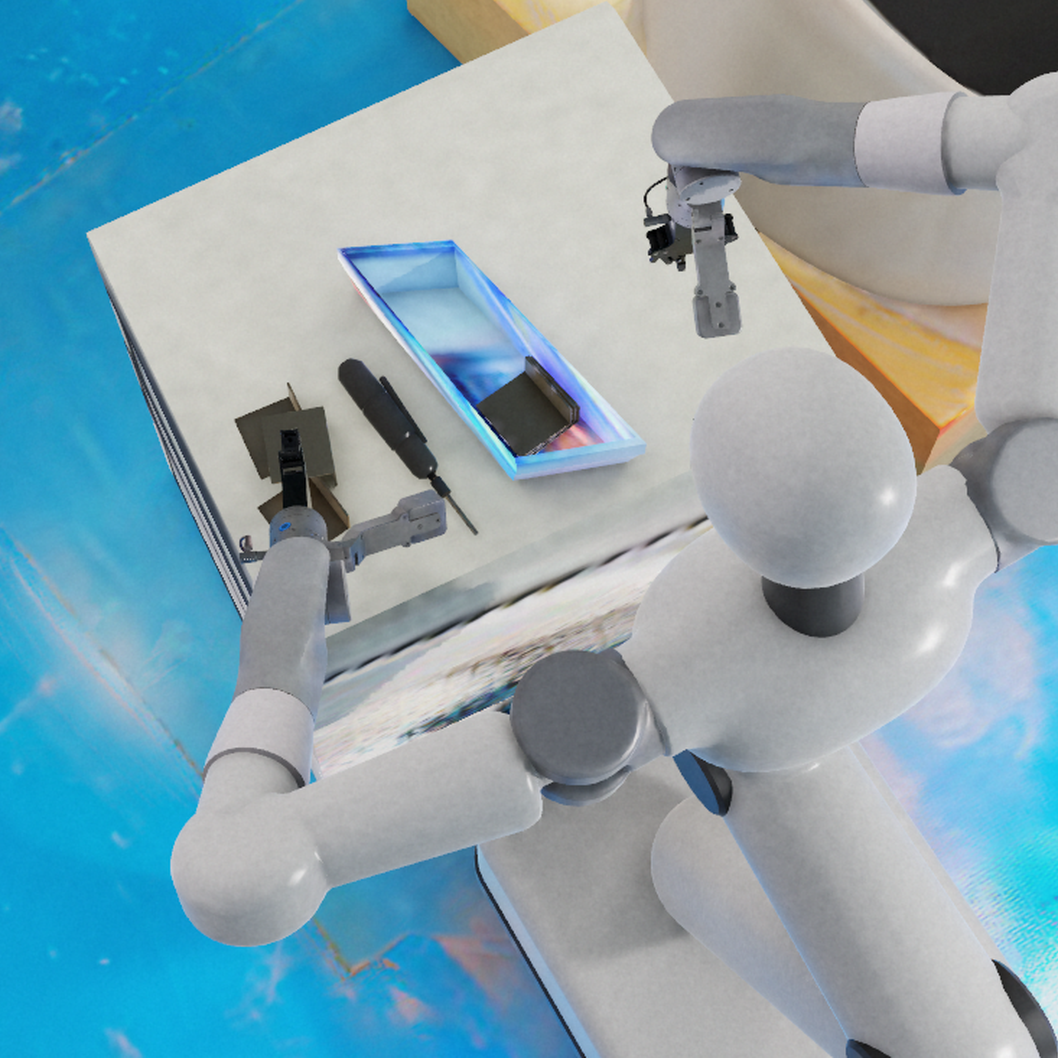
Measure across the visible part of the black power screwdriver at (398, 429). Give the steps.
Actual size ≈ 24.2 cm
Edges: (348, 359), (475, 535)
Size in pixels = √((475 − 348)² + (535 − 359)²) = 217 px
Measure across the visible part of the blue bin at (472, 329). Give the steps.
Actual size ≈ 34.2 cm
Edges: (373, 245), (586, 468)
Size in pixels = √((586 − 373)² + (468 − 245)²) = 308 px
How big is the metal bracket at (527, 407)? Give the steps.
Actual size ≈ 7.8 cm
Edges: (499, 432), (552, 386)
Size in pixels = √((552 − 499)² + (432 − 386)²) = 70 px
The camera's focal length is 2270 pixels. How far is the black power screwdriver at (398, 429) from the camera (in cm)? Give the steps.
Distance from the camera = focal length × actual size ÷ size in pixels = 2270 × 24.2 ÷ 217 = 253.2 cm
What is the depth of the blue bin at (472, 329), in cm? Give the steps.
Distance from the camera = focal length × actual size ÷ size in pixels = 2270 × 34.2 ÷ 308 = 252.1 cm
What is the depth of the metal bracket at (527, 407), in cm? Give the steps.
Distance from the camera = focal length × actual size ÷ size in pixels = 2270 × 7.8 ÷ 70 = 252.9 cm
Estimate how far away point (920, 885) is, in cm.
216.9
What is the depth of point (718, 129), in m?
2.087
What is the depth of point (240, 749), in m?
1.926
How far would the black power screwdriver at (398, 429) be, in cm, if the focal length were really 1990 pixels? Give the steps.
Distance from the camera = focal length × actual size ÷ size in pixels = 1990 × 24.2 ÷ 217 = 221.9 cm
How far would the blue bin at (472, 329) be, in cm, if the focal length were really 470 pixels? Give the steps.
Distance from the camera = focal length × actual size ÷ size in pixels = 470 × 34.2 ÷ 308 = 52.2 cm
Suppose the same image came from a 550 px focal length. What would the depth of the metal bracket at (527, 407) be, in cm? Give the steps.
Distance from the camera = focal length × actual size ÷ size in pixels = 550 × 7.8 ÷ 70 = 61.3 cm
